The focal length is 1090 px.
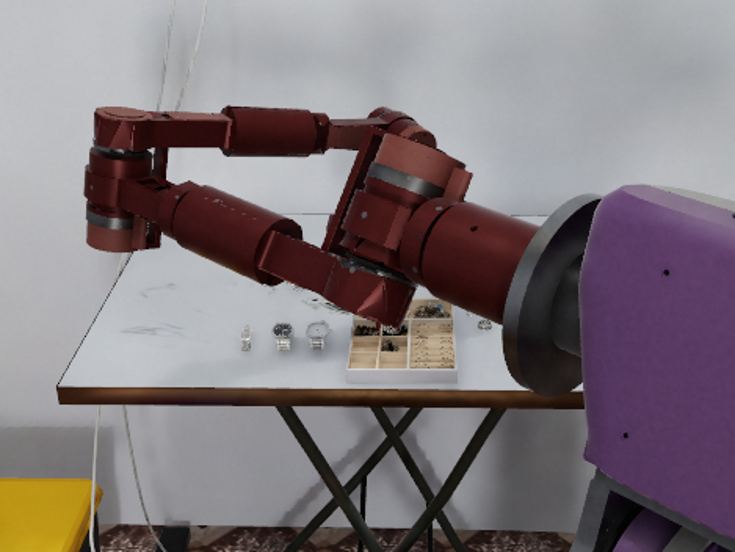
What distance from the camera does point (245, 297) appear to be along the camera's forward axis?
1765mm

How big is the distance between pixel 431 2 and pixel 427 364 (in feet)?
2.264

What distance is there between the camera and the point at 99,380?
154.9 centimetres

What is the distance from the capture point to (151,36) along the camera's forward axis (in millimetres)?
1938

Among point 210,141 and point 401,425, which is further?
point 401,425

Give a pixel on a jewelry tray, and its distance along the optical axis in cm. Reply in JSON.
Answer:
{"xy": [405, 372], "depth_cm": 151.0}

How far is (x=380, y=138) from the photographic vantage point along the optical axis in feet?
3.500

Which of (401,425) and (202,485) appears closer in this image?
(401,425)

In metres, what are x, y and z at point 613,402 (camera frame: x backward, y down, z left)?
(-0.797, 0.093, -0.181)

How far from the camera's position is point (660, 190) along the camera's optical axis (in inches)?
33.20

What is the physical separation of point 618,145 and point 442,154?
1043 mm

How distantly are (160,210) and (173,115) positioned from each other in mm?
143

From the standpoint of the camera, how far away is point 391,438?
2.096 m

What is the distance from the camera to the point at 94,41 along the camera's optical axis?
194.8 centimetres

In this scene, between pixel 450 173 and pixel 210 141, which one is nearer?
pixel 450 173

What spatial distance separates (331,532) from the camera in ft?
7.848

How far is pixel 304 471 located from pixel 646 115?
1.034 m

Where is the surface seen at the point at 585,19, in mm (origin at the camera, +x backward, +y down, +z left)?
(-1869, -443, -376)
